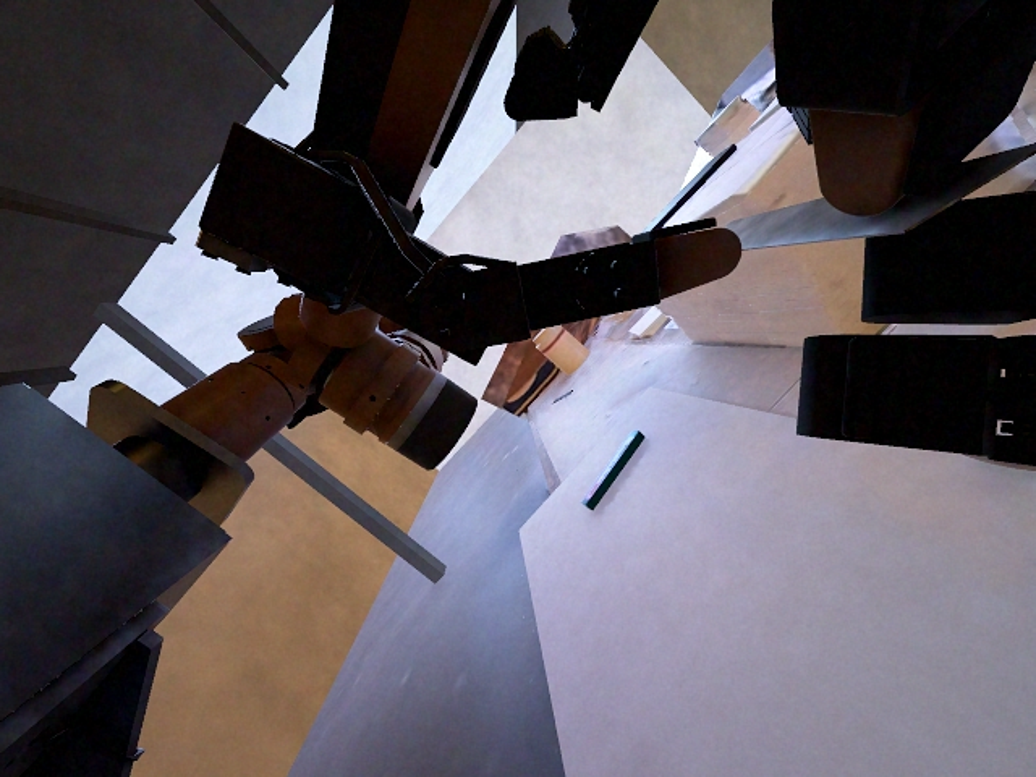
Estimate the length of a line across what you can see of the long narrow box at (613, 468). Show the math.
True size ≈ 11.6 cm
Opposite edges: (586, 506), (640, 432)
Size in pixels = √((640 − 586)² + (506 − 432)²) = 92 px
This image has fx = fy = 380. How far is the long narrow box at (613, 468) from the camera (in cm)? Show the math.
Distance from the camera = focal length × true size ÷ size in pixels = 380 × 11.6 ÷ 92 = 47.9 cm
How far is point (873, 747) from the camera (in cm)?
15.5
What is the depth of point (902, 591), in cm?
18.3
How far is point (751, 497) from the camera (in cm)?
29.1
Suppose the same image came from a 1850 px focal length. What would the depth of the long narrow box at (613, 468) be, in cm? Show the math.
Distance from the camera = focal length × true size ÷ size in pixels = 1850 × 11.6 ÷ 92 = 233.3 cm
